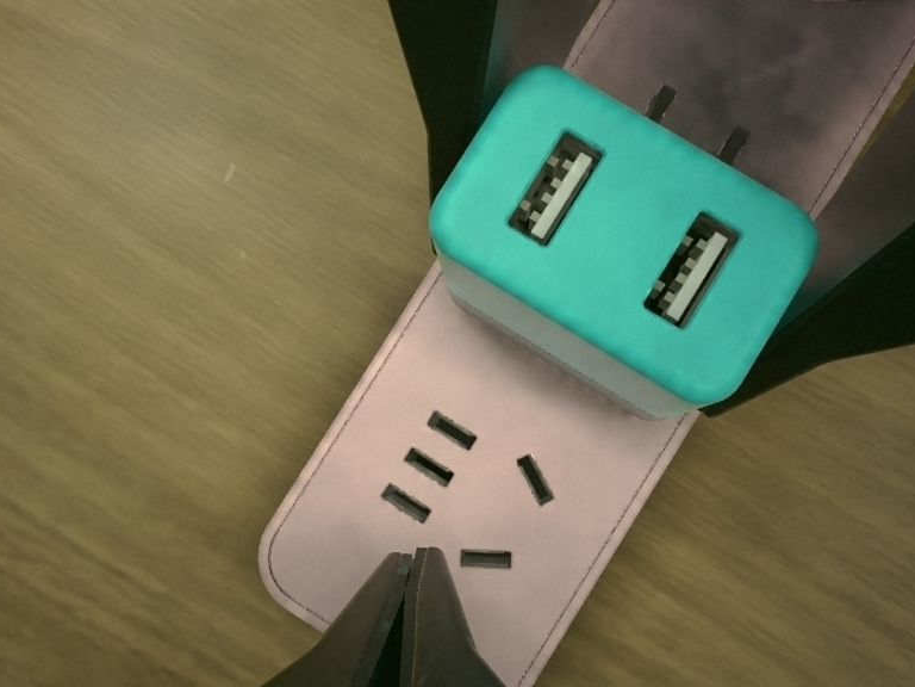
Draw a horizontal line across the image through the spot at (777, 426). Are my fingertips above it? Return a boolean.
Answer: False.
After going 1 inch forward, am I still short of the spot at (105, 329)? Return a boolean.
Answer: true
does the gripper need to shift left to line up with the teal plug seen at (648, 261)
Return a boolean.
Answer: false
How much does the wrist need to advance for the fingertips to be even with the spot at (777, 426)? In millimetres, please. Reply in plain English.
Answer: Ignoring sideways offset, the spot at (777, 426) is ahead of the fingertips along the gripper's pointing direction by 45 millimetres.
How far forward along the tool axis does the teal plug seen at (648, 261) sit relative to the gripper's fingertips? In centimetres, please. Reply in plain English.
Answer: The remaining forward travel before the fingers are even with the teal plug seen at (648, 261) is 1.5 centimetres.
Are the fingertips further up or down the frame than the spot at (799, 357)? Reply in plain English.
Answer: In the frame, the fingertips appear further down.
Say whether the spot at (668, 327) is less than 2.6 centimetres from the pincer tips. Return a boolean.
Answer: false
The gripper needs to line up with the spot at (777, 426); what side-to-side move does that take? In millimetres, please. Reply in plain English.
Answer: With respect to the gripper tips, the lateral displacement of the spot at (777, 426) is 59 millimetres to the right.
